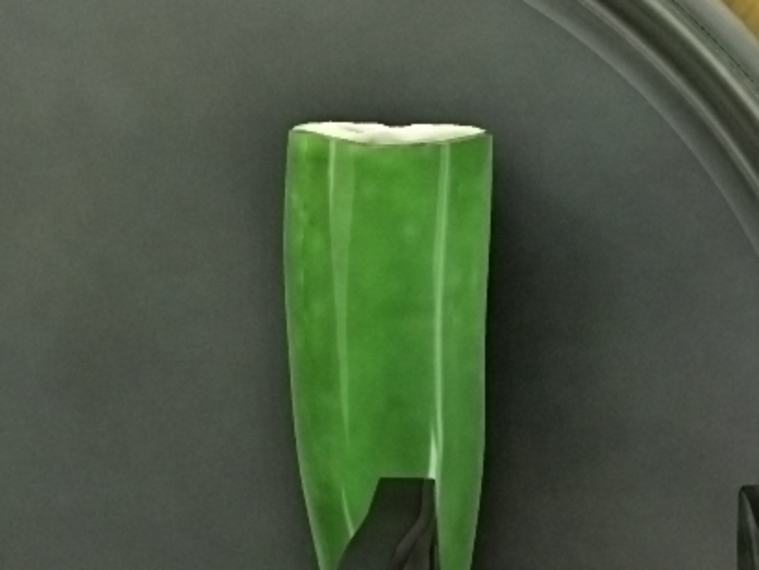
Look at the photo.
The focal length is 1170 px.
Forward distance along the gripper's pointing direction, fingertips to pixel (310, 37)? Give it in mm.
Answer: 120
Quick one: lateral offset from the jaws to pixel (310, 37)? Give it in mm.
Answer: left 56
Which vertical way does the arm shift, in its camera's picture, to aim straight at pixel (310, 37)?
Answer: up
